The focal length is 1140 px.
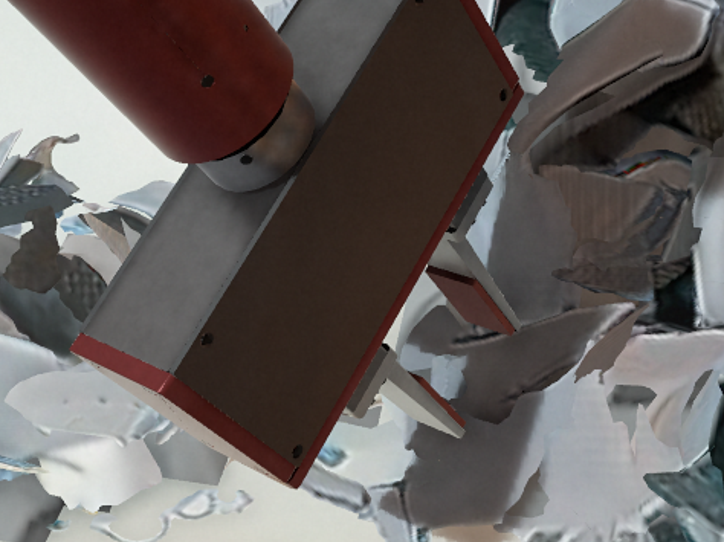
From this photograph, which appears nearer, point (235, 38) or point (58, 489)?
point (235, 38)

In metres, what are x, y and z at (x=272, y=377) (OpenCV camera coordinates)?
(-0.026, 0.031, 0.336)

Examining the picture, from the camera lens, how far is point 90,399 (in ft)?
1.400

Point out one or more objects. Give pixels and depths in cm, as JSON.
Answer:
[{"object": "fabric trimming", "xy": [196, 507], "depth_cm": 46.7}]

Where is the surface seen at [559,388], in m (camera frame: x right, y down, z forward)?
(0.076, 0.045, 0.437)

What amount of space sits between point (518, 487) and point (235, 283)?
176mm

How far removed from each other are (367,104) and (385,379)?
0.321 ft

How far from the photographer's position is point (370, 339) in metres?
0.367

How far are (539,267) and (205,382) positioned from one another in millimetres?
192

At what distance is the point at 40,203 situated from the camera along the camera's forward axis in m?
0.489

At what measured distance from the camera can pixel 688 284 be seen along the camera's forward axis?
47.4cm

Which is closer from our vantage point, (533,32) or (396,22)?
(396,22)

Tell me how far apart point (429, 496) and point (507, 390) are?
0.176 ft

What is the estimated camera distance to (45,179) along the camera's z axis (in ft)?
1.702

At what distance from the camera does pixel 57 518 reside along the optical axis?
18.44 inches

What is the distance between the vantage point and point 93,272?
496mm

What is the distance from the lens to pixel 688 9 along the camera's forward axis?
19.28 inches
